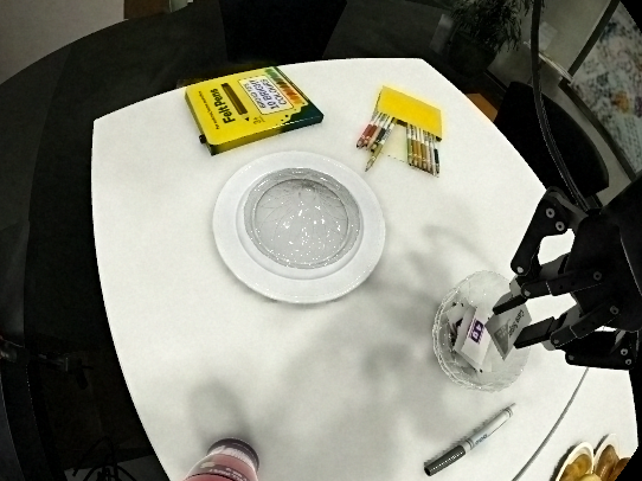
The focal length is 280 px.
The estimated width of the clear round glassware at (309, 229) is 4.9 in.
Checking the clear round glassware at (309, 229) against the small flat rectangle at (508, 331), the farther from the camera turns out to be the clear round glassware.
